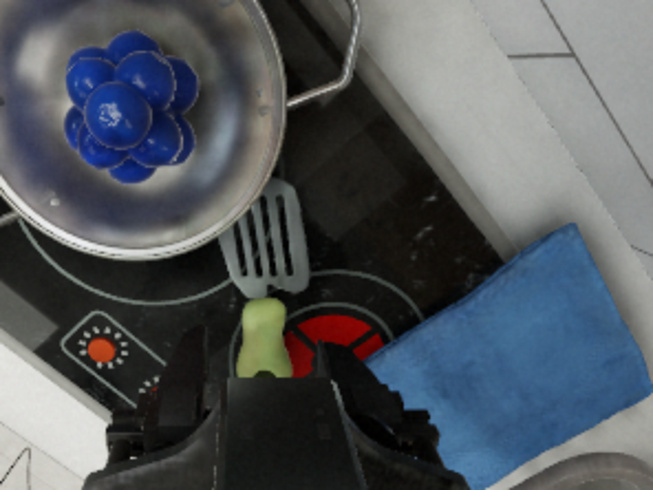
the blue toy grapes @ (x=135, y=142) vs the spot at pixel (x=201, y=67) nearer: The blue toy grapes @ (x=135, y=142)
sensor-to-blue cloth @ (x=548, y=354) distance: 21.5 cm
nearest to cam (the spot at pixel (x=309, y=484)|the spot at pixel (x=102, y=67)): The spot at pixel (x=309, y=484)
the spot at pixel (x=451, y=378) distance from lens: 21.4 cm
